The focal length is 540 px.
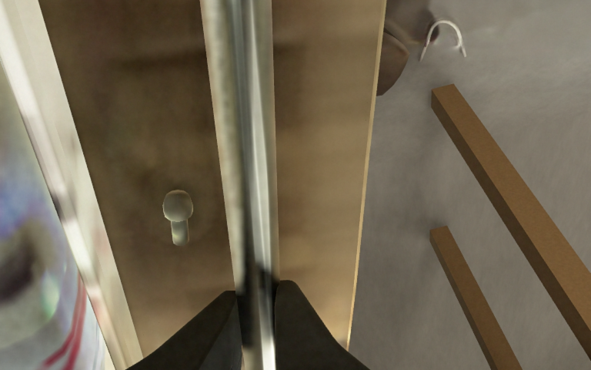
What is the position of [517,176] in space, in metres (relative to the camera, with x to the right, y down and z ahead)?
(0.315, -0.013, 0.769)

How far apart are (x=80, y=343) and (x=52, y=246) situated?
0.065 ft

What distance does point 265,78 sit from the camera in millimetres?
65

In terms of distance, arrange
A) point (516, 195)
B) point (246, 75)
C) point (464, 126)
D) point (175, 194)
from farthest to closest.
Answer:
1. point (464, 126)
2. point (516, 195)
3. point (175, 194)
4. point (246, 75)

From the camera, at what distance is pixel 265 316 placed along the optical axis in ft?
0.316

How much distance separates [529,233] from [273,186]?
2.273ft

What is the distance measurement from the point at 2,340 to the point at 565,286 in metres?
0.674

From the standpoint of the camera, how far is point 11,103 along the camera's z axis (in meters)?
0.066

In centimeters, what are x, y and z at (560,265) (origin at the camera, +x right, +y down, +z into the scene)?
(32.1, 9.7, 65.7)

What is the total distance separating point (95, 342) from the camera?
97 mm

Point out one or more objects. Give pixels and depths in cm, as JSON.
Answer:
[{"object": "silver rod", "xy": [249, 116], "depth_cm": 6.7}, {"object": "small screw", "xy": [177, 206], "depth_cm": 9.3}]

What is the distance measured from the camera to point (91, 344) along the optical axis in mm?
94

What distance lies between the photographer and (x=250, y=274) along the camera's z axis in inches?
3.46

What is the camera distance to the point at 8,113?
64mm

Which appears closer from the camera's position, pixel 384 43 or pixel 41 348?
pixel 41 348

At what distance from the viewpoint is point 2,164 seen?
62 mm

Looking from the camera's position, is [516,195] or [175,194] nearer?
[175,194]

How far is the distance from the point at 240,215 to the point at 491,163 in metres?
0.775
